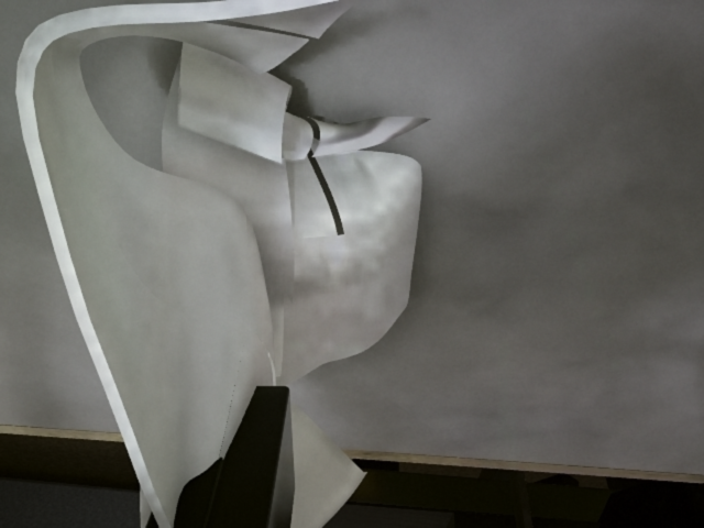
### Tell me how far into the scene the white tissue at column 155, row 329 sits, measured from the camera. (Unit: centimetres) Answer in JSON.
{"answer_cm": 8.9}

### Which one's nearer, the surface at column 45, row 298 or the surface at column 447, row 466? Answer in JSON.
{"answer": "surface at column 45, row 298"}

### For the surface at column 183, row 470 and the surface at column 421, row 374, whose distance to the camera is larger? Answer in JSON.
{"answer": "surface at column 421, row 374"}

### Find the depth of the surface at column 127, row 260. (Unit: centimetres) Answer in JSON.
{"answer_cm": 9.2}

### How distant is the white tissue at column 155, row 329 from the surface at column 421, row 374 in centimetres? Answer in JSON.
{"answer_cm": 14.7}

